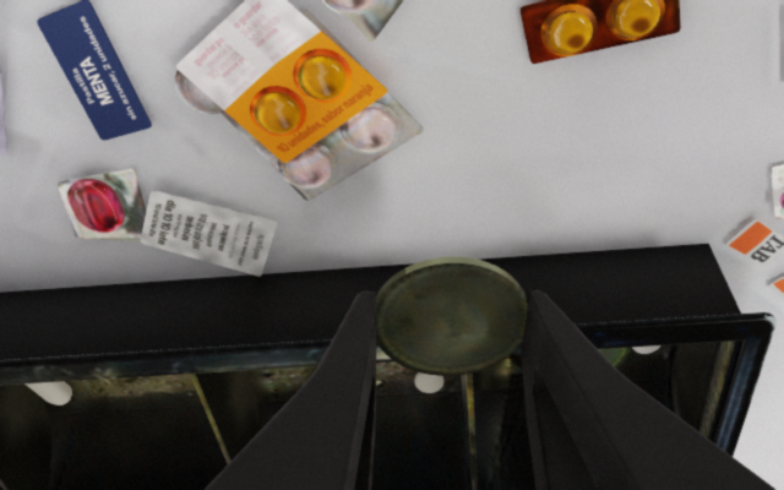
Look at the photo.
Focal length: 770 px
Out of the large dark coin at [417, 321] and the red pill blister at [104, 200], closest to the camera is the large dark coin.
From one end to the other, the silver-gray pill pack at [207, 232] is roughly 3 cm.
